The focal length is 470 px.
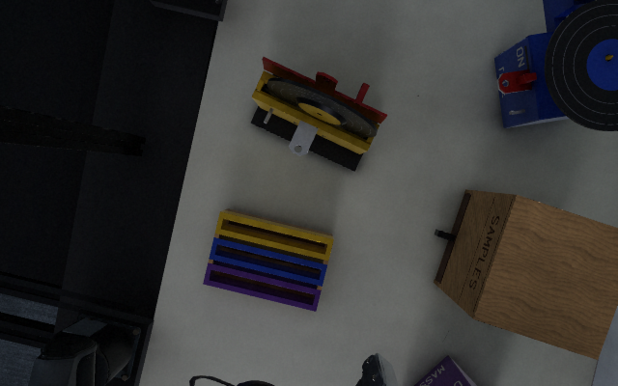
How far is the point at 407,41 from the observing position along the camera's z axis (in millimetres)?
724

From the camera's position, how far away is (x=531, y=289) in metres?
0.550

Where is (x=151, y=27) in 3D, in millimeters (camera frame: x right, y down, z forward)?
(-244, -256, 729)

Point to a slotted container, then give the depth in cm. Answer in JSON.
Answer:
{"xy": [245, 261], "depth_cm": 67.8}

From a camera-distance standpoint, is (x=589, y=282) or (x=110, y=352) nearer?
(x=589, y=282)

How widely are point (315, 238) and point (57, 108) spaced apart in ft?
1.485

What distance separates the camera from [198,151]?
2.409 feet

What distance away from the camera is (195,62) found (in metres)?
0.731

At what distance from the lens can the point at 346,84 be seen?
2.387 ft

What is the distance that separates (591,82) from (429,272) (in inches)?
13.71

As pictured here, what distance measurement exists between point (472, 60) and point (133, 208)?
0.574 m

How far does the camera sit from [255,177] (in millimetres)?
735

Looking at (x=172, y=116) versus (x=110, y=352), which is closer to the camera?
(x=110, y=352)

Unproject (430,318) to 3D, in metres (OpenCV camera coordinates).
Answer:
(0.190, 0.198, 0.741)

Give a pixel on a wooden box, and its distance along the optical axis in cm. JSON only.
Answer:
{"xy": [535, 246], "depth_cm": 54.8}

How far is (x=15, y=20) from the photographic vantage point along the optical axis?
0.733 meters

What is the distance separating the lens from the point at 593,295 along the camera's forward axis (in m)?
0.550

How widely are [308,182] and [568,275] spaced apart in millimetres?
372

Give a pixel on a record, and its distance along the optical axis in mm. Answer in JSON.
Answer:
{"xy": [323, 101], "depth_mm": 539}

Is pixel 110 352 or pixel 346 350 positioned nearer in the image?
pixel 110 352
